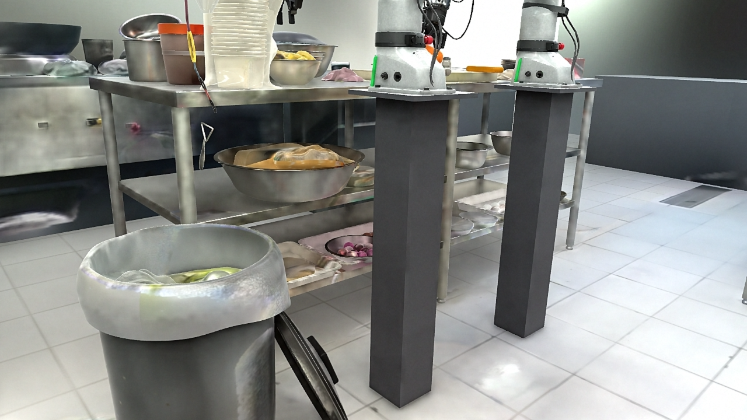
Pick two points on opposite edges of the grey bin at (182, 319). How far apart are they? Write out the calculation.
Actual size ≈ 34.4 cm
Edge pixels: (87, 321), (274, 321)
Apparent size = 274 − 87 = 187 px
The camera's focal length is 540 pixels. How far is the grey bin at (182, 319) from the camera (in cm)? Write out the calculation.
Distance = focal length × actual size ÷ apparent size = 540 × 34.4 ÷ 187 = 99.3 cm
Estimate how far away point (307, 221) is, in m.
2.288
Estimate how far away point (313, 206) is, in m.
1.628
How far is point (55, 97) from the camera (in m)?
2.498
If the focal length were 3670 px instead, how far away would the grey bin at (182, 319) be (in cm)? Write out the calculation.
Distance = focal length × actual size ÷ apparent size = 3670 × 34.4 ÷ 187 = 675.1 cm
